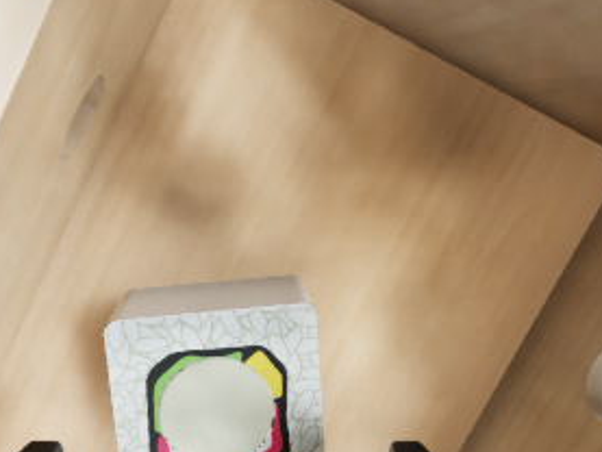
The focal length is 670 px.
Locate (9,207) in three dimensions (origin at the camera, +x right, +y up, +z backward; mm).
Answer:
(-35, 2, -79)

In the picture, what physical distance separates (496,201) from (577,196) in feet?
0.054

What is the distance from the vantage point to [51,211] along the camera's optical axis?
0.105m

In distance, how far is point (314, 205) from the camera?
0.437ft

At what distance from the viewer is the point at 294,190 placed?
0.132 meters

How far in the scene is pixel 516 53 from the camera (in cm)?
10.4

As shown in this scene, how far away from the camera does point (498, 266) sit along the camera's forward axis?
5.49 inches

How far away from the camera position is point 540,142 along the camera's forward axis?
0.136 meters

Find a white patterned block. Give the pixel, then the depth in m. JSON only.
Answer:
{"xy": [187, 381], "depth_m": 0.114}

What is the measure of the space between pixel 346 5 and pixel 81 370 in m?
0.088

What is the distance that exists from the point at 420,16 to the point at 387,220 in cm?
4.2

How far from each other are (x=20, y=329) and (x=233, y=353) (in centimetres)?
4.7

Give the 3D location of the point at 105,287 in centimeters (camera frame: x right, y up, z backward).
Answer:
(-3.9, -1.2, -13.1)

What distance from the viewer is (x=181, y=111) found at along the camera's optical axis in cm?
12.8

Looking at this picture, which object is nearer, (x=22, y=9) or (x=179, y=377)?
(x=22, y=9)

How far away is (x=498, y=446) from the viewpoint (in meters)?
0.133
